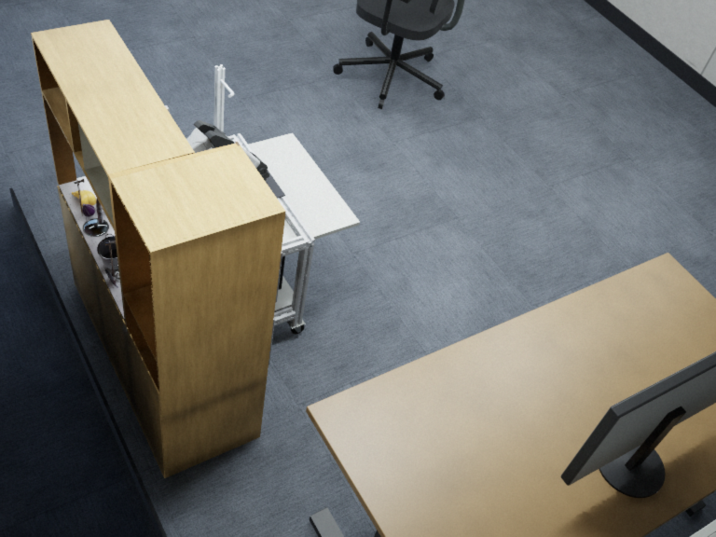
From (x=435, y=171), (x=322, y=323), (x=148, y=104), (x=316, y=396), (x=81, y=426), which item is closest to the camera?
(x=148, y=104)

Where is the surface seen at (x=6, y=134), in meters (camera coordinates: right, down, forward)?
(-1.688, -0.641, 3.873)

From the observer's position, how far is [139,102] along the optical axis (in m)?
2.328

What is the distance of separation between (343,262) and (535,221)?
1040mm

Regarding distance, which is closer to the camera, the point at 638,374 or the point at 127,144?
the point at 127,144

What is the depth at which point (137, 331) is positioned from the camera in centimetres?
263.7

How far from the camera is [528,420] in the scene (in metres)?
2.370

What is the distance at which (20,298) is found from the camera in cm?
326.8

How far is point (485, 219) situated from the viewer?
3.979 m

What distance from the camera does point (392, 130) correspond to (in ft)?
14.207

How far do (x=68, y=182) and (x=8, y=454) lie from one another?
3.238ft

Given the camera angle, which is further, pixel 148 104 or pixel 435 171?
pixel 435 171

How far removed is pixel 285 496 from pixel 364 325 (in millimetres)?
844

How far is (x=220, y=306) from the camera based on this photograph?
7.487 feet

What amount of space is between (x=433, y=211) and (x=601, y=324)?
1452 millimetres

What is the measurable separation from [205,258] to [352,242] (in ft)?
5.553

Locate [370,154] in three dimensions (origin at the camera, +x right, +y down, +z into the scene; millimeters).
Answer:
(65, -590, 4174)

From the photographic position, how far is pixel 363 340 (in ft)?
11.100

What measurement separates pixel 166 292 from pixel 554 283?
2.174 metres

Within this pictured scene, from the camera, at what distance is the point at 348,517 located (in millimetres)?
2863

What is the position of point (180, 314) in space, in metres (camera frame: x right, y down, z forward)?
(-0.486, 0.126, 2.212)

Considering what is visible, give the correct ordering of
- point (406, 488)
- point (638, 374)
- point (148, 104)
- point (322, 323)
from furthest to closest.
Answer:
point (322, 323)
point (638, 374)
point (148, 104)
point (406, 488)

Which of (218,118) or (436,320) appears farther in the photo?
(436,320)
